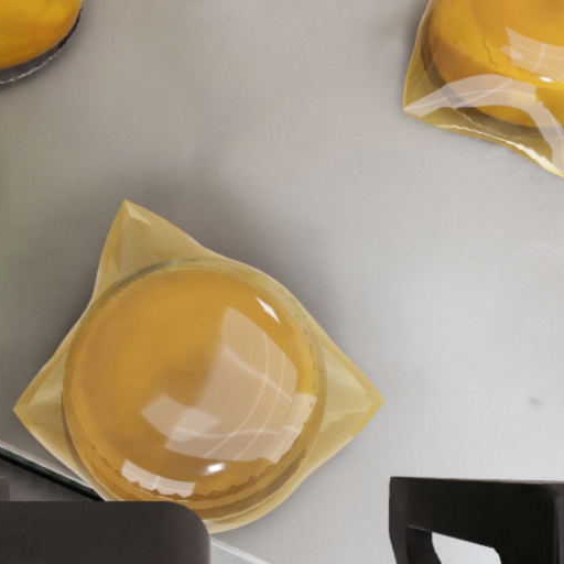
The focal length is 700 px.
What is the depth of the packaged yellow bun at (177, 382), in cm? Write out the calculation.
Physical span ~ 8.8 cm
Opposite edges: (73, 326), (324, 462)
Apparent span = sqrt((324 - 73)**2 + (462 - 326)**2) = 285 px
Depth = focal length * physical span / apparent span = 700 * 8.8 / 285 = 21.6 cm
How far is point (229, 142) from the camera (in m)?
0.284
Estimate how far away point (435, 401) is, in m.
0.241
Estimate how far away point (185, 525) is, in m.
0.083
